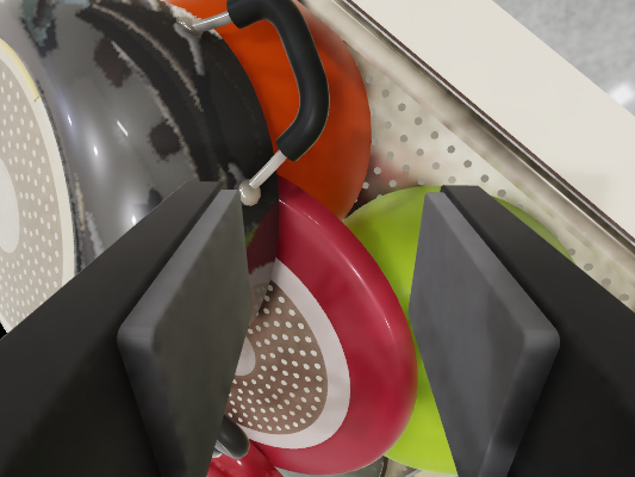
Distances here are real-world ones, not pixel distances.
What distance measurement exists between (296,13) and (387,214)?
0.467ft

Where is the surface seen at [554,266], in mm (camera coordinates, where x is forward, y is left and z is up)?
(39, -26, -3)

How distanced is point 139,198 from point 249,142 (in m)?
0.057

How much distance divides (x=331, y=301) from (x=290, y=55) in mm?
122

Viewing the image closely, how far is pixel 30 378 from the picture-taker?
0.085ft

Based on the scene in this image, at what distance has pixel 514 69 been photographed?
3.84 inches

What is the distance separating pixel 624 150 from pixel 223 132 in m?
0.146

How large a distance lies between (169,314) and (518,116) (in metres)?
0.105

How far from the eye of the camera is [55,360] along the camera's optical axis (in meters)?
0.027

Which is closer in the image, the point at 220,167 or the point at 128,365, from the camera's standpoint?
the point at 128,365

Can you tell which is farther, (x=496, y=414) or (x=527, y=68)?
(x=527, y=68)

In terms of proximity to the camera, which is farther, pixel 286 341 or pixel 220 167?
pixel 286 341

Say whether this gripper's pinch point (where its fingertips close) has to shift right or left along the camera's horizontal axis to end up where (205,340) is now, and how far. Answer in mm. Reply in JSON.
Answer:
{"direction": "left", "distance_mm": 16}

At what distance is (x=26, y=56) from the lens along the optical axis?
0.501ft

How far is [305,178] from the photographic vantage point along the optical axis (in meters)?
0.237

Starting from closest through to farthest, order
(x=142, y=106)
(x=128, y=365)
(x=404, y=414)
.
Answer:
(x=128, y=365) < (x=142, y=106) < (x=404, y=414)

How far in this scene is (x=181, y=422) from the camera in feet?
0.124

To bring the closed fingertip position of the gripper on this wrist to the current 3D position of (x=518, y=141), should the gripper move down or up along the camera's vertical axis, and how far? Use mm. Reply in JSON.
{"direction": "up", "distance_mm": 31}

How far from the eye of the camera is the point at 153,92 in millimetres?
151

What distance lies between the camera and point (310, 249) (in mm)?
194

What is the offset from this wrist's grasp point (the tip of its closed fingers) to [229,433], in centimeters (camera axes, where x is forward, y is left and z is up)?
(6.5, 3.5, -6.8)

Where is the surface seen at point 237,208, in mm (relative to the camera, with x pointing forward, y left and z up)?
(61, 13, 5)

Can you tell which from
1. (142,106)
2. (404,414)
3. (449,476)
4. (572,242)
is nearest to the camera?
(142,106)

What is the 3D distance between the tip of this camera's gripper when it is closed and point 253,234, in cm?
11.8

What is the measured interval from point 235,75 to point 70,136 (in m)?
0.080

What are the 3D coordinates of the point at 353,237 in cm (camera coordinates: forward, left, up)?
(19.2, -1.9, 0.0)

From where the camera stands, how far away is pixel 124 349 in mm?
32
